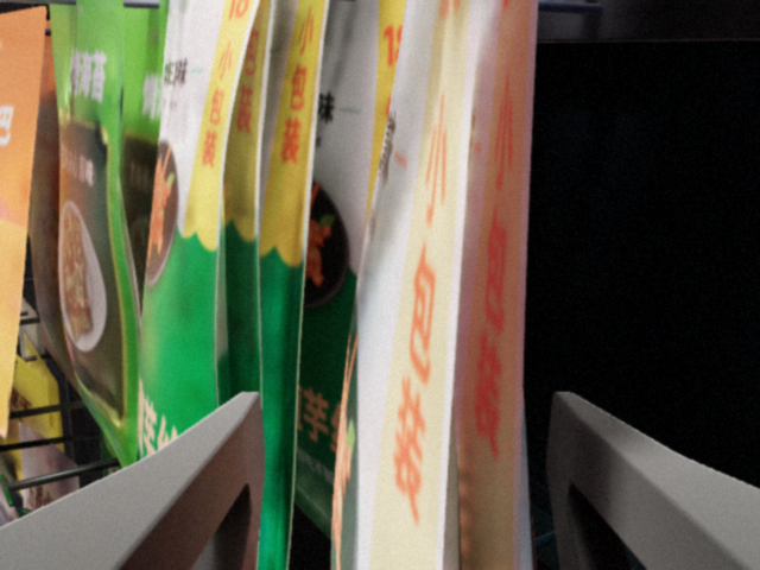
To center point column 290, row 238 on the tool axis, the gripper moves 32 mm left and 30 mm down.
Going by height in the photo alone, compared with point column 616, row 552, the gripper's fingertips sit higher.
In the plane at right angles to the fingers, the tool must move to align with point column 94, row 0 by 136 mm left and 16 mm up.
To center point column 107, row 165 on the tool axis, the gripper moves 128 mm left and 50 mm down.
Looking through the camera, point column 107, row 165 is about 391 mm away.
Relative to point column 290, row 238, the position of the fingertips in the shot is lower.
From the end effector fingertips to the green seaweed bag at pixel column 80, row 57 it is 359 mm.
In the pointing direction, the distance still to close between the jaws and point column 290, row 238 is 138 mm.
